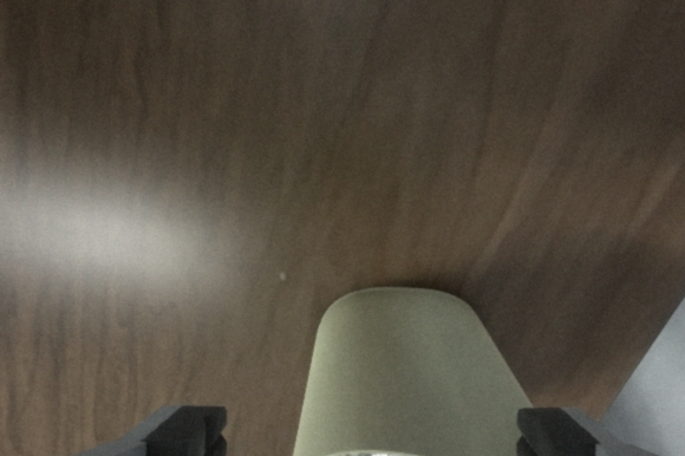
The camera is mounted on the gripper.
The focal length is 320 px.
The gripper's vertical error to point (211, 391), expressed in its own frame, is 8.0 centimeters down.
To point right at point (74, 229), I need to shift 21.4 centimeters left and 5.7 centimeters up.
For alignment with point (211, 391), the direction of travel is left.
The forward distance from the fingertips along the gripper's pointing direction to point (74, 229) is 14.7 centimeters.
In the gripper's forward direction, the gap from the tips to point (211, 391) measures 19.2 centimeters.
